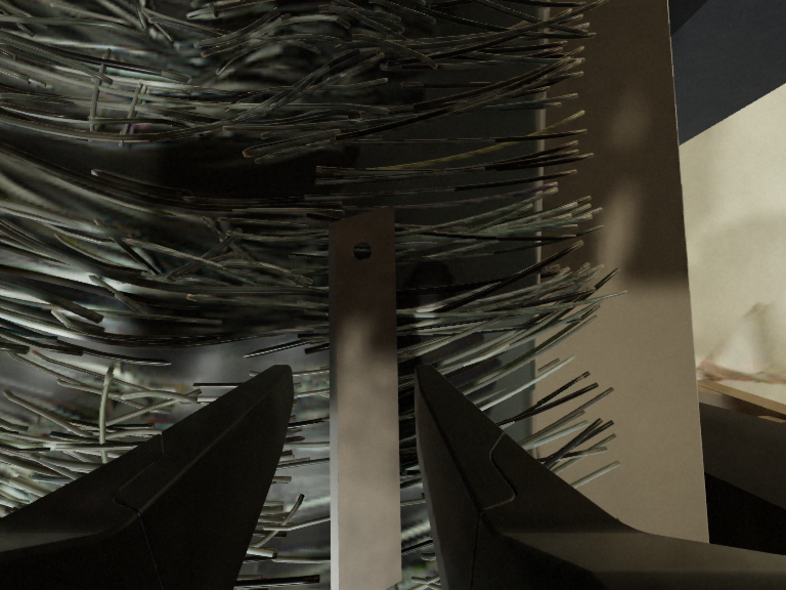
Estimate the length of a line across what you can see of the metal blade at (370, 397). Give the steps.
Actual size ≈ 1.8 cm
Edge pixels: (329, 397), (398, 397)
Apparent size = 398 − 329 = 69 px
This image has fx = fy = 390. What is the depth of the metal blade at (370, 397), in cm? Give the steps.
Distance from the camera = focal length × actual size ÷ apparent size = 390 × 1.8 ÷ 69 = 10.2 cm
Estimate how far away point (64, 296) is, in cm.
11.9
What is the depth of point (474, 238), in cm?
12.6
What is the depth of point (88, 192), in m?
0.12
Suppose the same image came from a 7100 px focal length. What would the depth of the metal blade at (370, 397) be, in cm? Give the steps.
Distance from the camera = focal length × actual size ÷ apparent size = 7100 × 1.8 ÷ 69 = 185.2 cm
